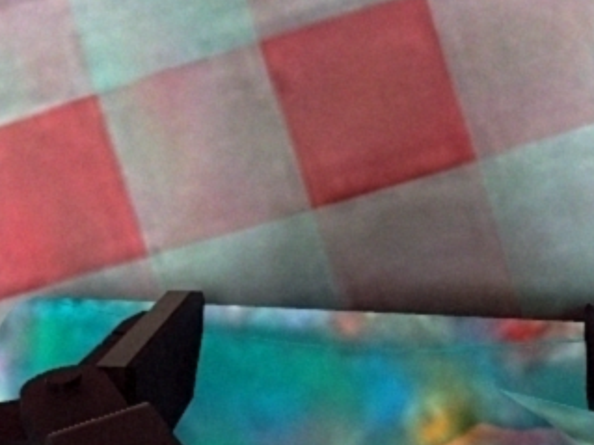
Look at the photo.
The camera sees the spot at pixel (501, 43) at a depth of 13.9 cm.
The spot at pixel (481, 73) has a depth from the camera of 14.1 cm.
The straight-line distance between the spot at pixel (161, 220) and the spot at pixel (533, 8) is 10.0 cm.
